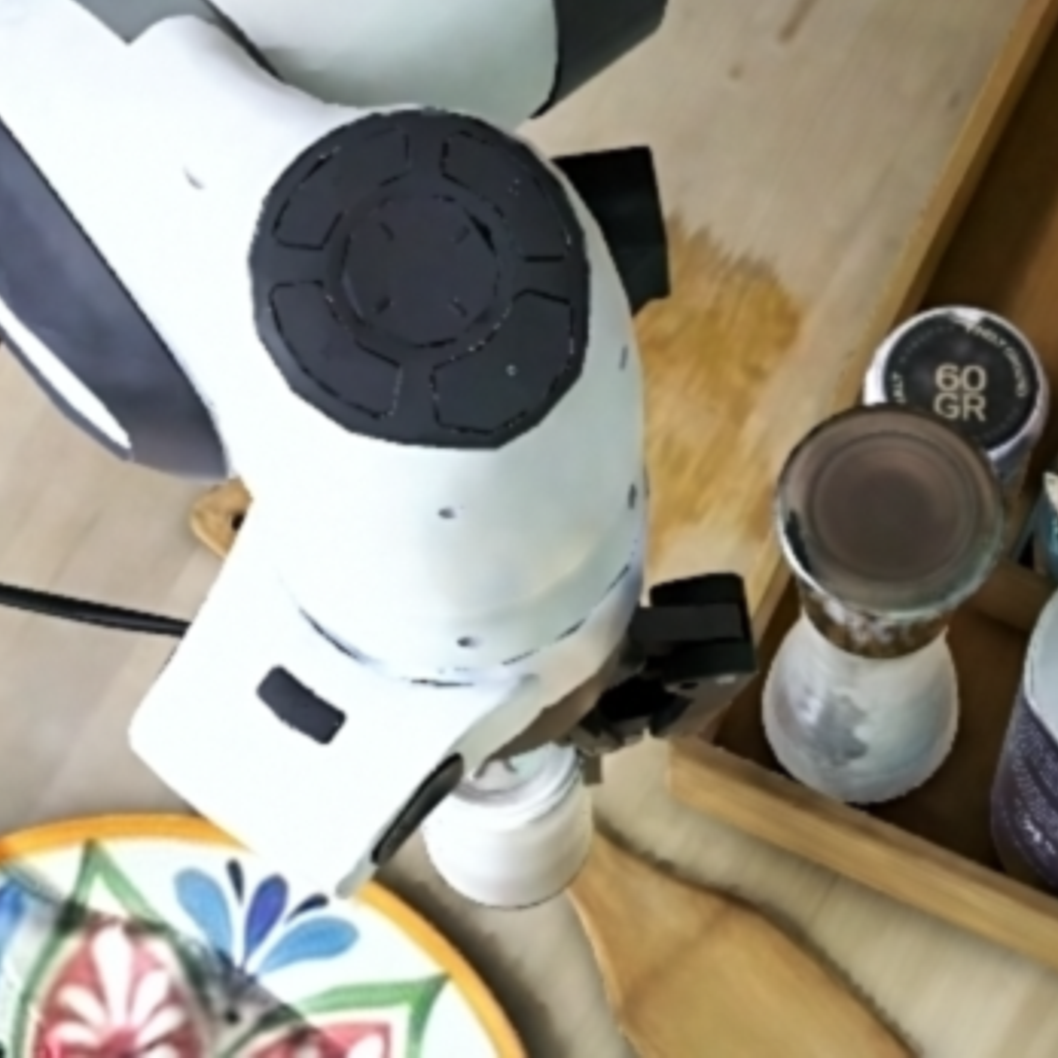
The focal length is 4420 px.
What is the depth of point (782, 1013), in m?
1.372
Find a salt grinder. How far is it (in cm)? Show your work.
Location: (870, 714)
Opposite edges: (762, 696), (956, 721)
Span in the image = √((956 - 762)² + (721 - 696)²) = 196 px
Physical span ≈ 6.1 cm
Depth = focal length · physical span / span in the image = 4420 · 6.1 / 196 = 137.6 cm
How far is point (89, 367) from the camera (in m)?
0.930
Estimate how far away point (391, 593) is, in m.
0.934
